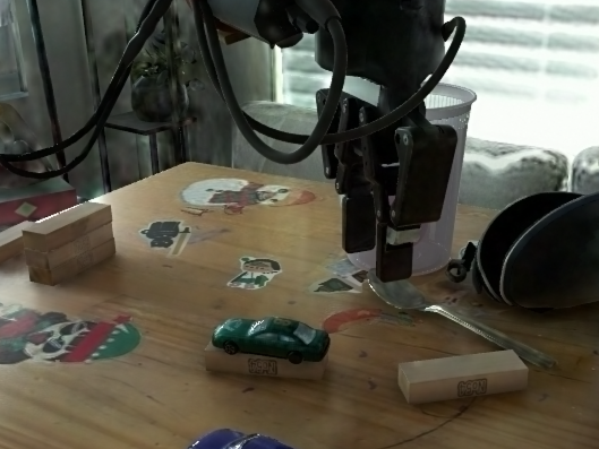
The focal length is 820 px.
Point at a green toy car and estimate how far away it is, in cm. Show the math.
Location: (304, 339)
Endpoints: (215, 330), (329, 346)
Span in pixels = √((329 - 215)² + (346 - 330)²) = 115 px
True span ≈ 7.3 cm
Distance = focal length × true span / span in pixels = 820 × 7.3 / 115 = 52.1 cm
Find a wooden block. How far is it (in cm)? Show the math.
Location: (455, 386)
Endpoints: (398, 384), (527, 368)
Span in pixels = √((527 - 398)² + (384 - 368)²) = 130 px
True span ≈ 7.8 cm
Distance = focal length × true span / span in pixels = 820 × 7.8 / 130 = 49.2 cm
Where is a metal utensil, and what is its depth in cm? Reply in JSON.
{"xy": [407, 291], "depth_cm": 61.8}
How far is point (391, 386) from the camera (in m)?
0.503
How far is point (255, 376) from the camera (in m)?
0.515
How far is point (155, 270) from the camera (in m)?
0.669
